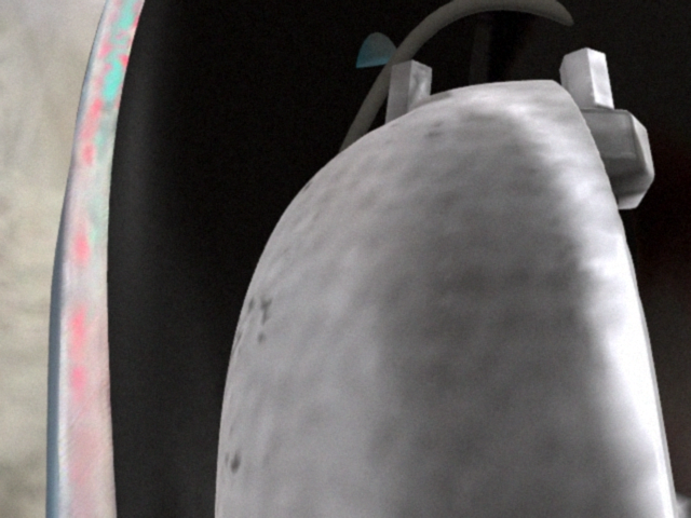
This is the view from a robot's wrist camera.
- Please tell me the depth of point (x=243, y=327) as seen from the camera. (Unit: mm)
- 81 mm.
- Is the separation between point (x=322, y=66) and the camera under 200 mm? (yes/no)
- No.
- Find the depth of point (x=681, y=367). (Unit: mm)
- 332 mm.
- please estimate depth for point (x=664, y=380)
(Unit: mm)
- 342 mm.
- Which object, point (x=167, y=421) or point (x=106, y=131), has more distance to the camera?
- Point (x=167, y=421).
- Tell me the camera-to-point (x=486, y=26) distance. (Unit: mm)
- 414 mm.
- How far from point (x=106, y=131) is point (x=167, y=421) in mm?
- 164 mm.
